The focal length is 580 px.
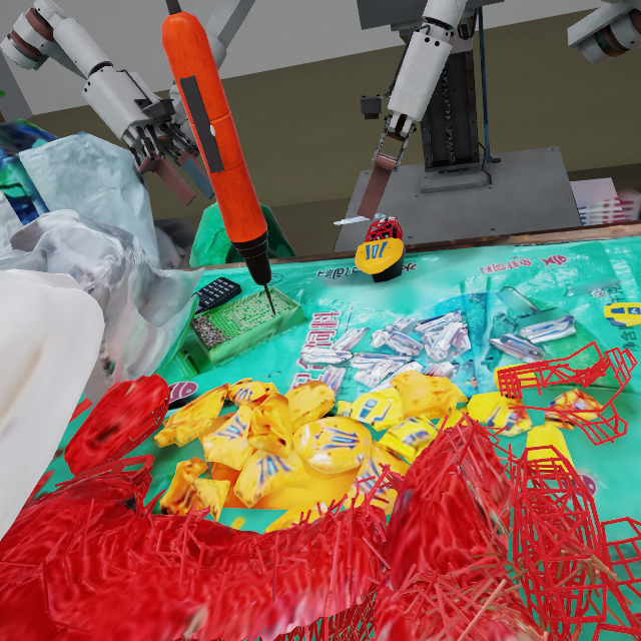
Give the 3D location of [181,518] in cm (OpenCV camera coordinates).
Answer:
(-11.2, 16.0, 47.1)

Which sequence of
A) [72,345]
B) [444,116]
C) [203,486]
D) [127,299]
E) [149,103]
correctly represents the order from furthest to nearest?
1. [444,116]
2. [149,103]
3. [127,299]
4. [203,486]
5. [72,345]

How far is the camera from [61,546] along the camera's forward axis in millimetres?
429

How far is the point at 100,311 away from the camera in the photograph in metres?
0.384

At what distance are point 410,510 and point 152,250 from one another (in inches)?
78.71

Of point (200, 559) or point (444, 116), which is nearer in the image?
point (200, 559)

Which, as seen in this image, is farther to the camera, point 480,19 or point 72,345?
point 480,19

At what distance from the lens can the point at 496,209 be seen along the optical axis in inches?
54.81

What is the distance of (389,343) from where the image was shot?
66.0 centimetres

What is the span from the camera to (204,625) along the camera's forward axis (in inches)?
14.60

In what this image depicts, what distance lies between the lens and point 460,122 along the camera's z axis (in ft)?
4.881

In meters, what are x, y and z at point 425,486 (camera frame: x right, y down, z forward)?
(0.079, 0.126, 0.442)

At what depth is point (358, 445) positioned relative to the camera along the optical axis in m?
0.533

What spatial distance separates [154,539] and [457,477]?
0.236 metres

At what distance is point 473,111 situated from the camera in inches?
56.32

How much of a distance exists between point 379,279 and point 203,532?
16.22 inches

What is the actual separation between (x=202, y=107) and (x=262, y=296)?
318 millimetres
